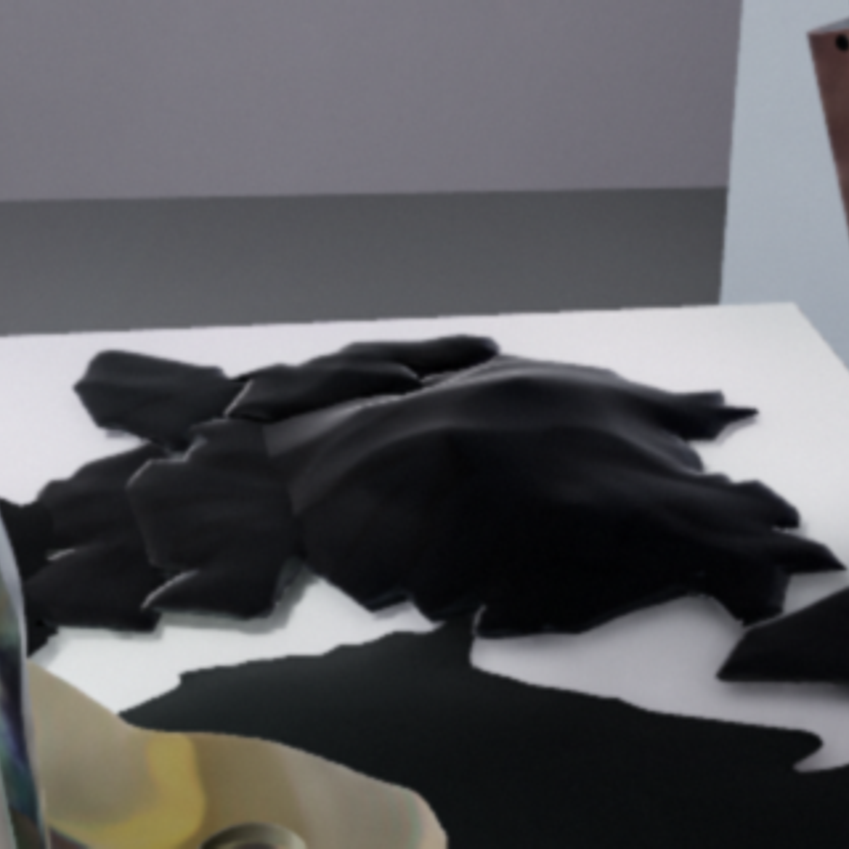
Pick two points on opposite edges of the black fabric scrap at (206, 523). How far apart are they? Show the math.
Physical size: about 5.8 cm
Opposite edges: (141, 532), (291, 512)
Size in pixels = sqrt((291 - 141)^2 + (532 - 512)^2) = 151 px
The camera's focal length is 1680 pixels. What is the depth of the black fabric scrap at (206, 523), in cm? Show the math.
Depth = focal length * physical size / size in pixels = 1680 * 5.8 / 151 = 64.5 cm
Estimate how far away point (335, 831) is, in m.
0.323
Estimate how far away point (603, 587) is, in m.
0.604
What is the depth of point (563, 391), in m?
0.704
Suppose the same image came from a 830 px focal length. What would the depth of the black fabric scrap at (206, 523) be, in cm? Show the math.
Depth = focal length * physical size / size in pixels = 830 * 5.8 / 151 = 31.9 cm
